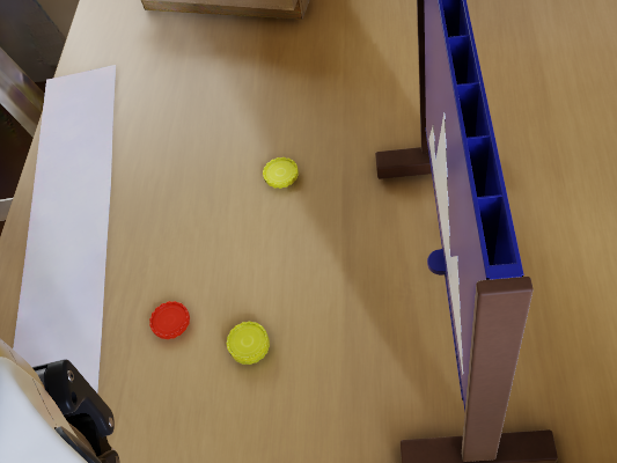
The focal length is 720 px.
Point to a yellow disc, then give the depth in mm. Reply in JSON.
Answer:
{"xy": [278, 167], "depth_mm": 657}

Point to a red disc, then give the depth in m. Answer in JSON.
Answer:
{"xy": [163, 315], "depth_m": 0.587}

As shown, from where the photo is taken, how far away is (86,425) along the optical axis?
354 millimetres

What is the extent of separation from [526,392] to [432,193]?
0.189 meters

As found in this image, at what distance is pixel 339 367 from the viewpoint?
544mm

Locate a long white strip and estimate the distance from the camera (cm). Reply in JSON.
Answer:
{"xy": [82, 126], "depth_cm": 72.6}

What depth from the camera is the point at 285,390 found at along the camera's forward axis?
54.0cm

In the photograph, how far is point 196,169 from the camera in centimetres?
67.5

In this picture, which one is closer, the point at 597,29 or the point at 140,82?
the point at 597,29

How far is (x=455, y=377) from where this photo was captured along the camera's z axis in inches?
20.69

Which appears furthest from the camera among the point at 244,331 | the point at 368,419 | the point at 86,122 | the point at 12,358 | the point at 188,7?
the point at 188,7

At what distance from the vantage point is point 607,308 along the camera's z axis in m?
0.538

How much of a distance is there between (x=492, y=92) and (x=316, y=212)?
207 mm

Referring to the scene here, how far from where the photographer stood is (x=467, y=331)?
400 mm

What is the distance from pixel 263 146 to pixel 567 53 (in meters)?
0.305

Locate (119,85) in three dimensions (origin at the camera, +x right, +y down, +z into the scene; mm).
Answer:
(-195, -152, 755)

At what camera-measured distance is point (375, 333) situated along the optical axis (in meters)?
0.555

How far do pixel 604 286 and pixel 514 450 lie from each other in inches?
6.13

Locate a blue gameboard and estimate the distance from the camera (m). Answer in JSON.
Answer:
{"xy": [446, 86], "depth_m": 0.390}

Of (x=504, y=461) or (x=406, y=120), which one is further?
(x=406, y=120)

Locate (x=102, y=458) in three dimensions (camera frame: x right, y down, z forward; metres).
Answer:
(-0.094, 0.103, 0.331)
